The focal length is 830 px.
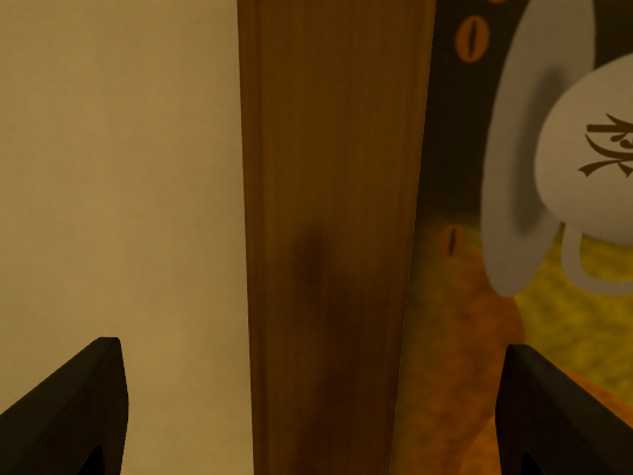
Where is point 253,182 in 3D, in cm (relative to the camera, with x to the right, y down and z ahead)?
(-0.8, -0.7, 10.7)

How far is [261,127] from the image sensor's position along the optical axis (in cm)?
10.3

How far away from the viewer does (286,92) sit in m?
0.100

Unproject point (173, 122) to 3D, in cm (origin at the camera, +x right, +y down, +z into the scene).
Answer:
(-2.8, -2.2, 16.3)

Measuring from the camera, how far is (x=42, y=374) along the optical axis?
0.207 metres

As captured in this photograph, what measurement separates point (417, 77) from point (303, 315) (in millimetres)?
39

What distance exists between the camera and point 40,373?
0.679 feet

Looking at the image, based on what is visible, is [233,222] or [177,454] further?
[177,454]

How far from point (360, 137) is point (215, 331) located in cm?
9.9

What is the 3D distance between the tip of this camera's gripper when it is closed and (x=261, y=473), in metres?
0.029

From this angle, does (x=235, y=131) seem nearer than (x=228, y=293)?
Yes

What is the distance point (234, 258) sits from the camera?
18.0 cm

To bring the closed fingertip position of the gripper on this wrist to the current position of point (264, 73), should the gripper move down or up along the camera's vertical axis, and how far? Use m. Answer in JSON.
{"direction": "up", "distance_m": 0.039}

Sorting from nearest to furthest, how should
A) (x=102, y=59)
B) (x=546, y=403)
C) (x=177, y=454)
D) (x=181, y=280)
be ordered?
(x=546, y=403), (x=102, y=59), (x=181, y=280), (x=177, y=454)

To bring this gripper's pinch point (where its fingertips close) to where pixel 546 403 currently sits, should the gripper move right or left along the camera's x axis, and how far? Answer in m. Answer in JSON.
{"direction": "right", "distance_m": 0.027}

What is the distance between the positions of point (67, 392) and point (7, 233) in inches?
3.94

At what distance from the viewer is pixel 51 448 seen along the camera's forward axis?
0.086 metres

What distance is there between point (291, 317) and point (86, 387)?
0.033 metres

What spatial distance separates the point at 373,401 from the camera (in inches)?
5.08

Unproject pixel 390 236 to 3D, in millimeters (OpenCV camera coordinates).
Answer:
(10, 0, 112)

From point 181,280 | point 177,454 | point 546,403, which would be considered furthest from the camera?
point 177,454

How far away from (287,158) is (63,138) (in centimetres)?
8.0

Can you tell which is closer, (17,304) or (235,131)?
(235,131)

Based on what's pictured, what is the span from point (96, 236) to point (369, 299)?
0.277 ft

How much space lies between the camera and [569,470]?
8.9 cm

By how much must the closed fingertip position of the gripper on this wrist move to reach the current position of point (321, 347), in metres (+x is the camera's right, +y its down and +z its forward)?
(0.001, -0.003, 0.004)

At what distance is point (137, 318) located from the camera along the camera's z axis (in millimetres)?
193
